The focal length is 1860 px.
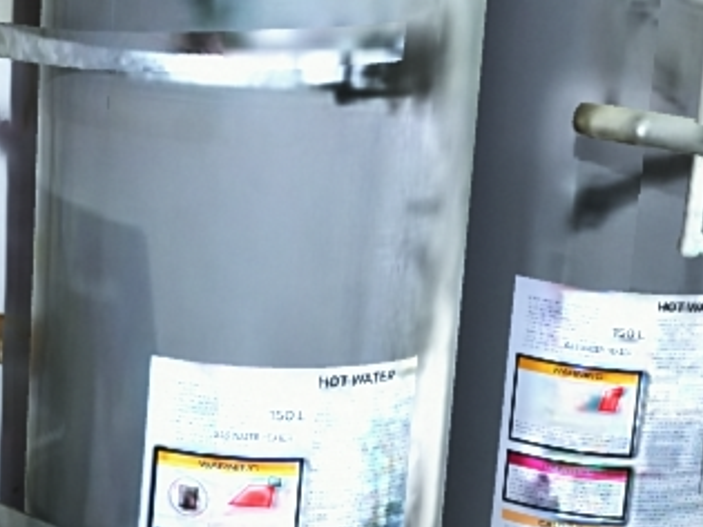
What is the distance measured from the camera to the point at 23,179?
2.267 metres

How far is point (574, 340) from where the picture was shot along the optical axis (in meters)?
2.278

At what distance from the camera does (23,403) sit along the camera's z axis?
234.3 cm

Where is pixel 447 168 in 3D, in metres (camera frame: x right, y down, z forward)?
(0.099, -0.098, 1.938)

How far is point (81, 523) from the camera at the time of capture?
77.13 inches

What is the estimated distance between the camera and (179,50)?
1.803m

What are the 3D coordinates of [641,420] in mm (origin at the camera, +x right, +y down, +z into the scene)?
(353, 192, 2295)

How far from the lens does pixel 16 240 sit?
227.9cm

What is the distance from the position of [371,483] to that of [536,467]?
0.437 meters

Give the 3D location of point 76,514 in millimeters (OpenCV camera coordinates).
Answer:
(-292, 268, 1962)

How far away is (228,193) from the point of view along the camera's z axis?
182.7 centimetres

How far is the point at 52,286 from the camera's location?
1.962 meters

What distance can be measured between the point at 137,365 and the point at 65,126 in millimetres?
258

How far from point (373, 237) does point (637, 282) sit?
1.623 feet

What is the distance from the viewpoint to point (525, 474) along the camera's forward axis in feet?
7.664
